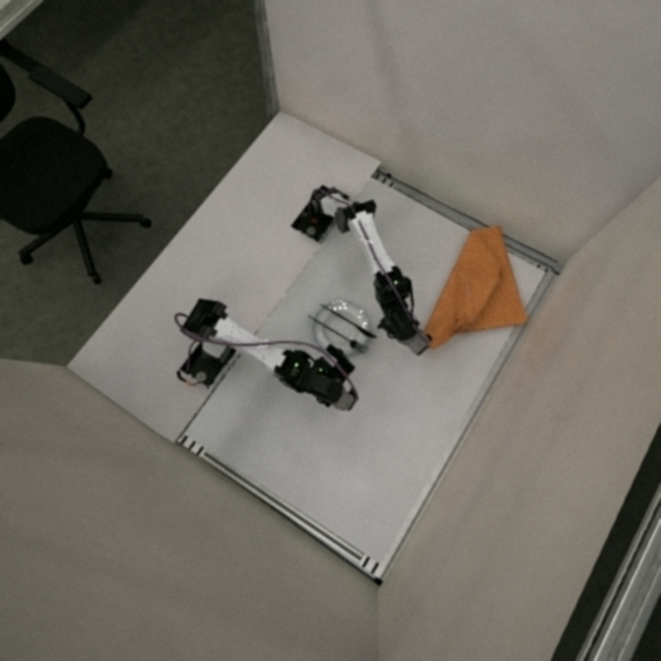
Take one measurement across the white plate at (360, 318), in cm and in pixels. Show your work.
True size ≈ 15.2 cm
Opposite edges: (313, 321), (359, 330)
Apparent size = sqrt((359 - 313)^2 + (330 - 321)^2) = 47 px
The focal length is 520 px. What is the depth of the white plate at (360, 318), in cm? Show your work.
Distance = focal length * true size / apparent size = 520 * 15.2 / 47 = 168.2 cm
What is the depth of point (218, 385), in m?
1.611
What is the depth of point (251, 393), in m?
1.606
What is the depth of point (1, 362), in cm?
131.5
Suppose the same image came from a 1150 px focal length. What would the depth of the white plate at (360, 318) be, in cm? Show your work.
Distance = focal length * true size / apparent size = 1150 * 15.2 / 47 = 371.9 cm
